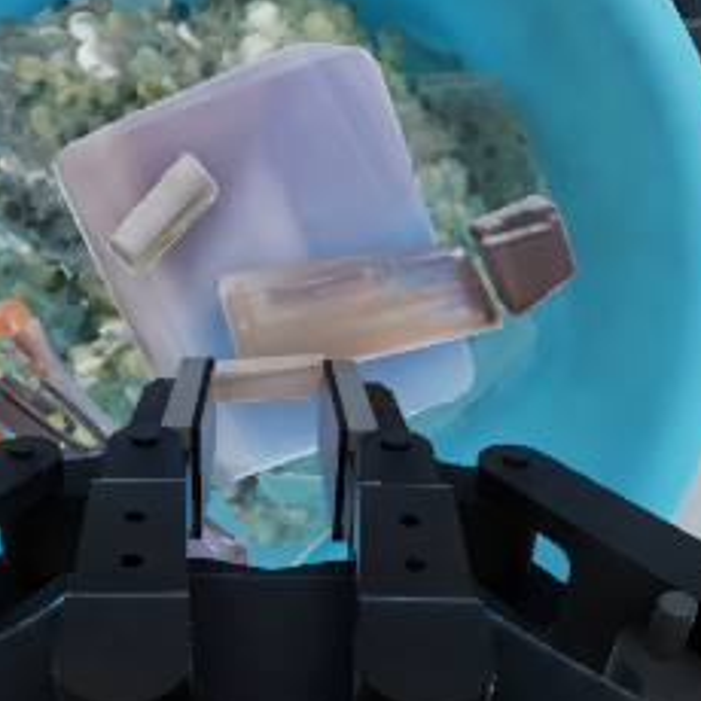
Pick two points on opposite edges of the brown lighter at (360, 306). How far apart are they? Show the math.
True span ≈ 5.7 cm
Opposite edges: (228, 327), (487, 287)
Span in pixels = √((487 - 228)² + (327 - 287)²) = 262 px
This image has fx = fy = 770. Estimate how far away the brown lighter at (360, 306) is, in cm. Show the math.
Depth = focal length · true span / span in pixels = 770 · 5.7 / 262 = 16.8 cm
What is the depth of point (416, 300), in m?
0.161
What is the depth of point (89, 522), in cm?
8.4
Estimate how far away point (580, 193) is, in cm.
17.5
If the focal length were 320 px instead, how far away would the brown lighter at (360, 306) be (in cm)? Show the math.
Depth = focal length · true span / span in pixels = 320 · 5.7 / 262 = 7.0 cm
